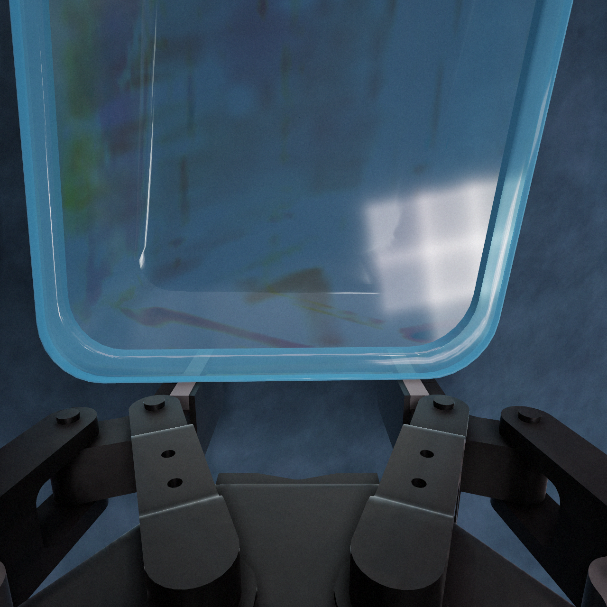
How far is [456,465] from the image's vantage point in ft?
0.264

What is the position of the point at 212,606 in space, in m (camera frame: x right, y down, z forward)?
(-0.011, 0.037, 0.055)

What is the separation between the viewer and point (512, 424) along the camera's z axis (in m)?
0.104

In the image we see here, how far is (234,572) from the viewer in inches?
2.27

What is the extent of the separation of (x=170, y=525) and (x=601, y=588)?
6.6cm

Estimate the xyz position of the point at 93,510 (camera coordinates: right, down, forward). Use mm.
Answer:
(-49, 48, 107)

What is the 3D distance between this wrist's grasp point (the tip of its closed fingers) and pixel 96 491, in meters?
0.070

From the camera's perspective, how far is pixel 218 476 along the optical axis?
3.50 inches

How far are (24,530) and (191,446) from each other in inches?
1.38

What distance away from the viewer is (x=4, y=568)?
0.075 meters

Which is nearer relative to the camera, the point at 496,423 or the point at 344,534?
the point at 344,534

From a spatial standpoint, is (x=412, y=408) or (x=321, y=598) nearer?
(x=321, y=598)

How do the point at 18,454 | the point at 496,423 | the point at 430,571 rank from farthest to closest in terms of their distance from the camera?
the point at 496,423 → the point at 18,454 → the point at 430,571

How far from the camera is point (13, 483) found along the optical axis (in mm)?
84

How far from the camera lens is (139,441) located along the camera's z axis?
8.8 centimetres

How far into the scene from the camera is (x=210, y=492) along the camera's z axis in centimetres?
7.4

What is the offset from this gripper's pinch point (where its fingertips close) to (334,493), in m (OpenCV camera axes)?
(0.007, 0.009, -0.073)

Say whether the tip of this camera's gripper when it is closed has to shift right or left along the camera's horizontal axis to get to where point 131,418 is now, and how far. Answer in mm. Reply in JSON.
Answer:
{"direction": "left", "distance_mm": 39}

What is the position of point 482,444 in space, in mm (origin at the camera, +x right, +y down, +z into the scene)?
(41, 32, 106)

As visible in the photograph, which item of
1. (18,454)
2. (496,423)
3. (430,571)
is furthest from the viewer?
(496,423)

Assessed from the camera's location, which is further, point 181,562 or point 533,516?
point 533,516

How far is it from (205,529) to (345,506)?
0.088 ft

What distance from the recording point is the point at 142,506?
71 millimetres

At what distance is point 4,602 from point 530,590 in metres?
0.079

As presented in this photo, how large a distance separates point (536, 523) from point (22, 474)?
10.6cm

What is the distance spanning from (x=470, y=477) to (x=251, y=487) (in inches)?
2.17
